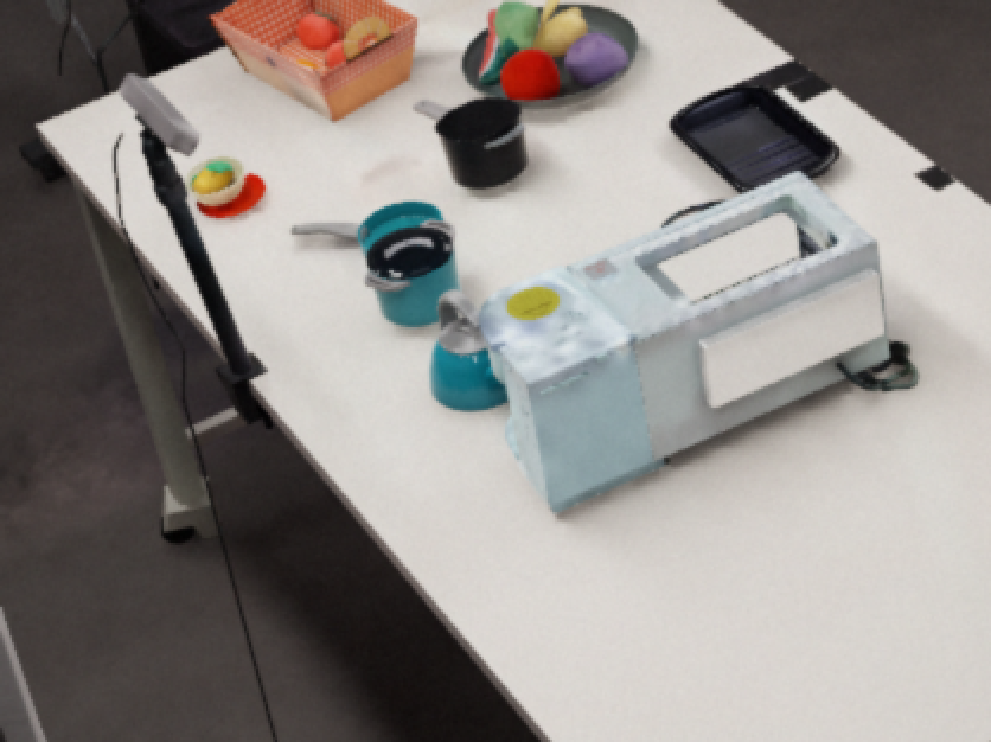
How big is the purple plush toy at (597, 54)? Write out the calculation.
Actual size ≈ 7.7 cm
Edge pixels: (573, 79), (613, 39)
Apparent size = √((613 - 573)² + (79 - 39)²) = 57 px
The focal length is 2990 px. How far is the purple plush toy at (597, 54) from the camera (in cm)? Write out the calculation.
Distance from the camera = focal length × actual size / apparent size = 2990 × 7.7 / 57 = 403.9 cm
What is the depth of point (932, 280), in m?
3.67
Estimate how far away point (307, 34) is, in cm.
427.9
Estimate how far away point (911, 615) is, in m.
3.22
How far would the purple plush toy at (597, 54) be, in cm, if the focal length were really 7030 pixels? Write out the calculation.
Distance from the camera = focal length × actual size / apparent size = 7030 × 7.7 / 57 = 949.7 cm
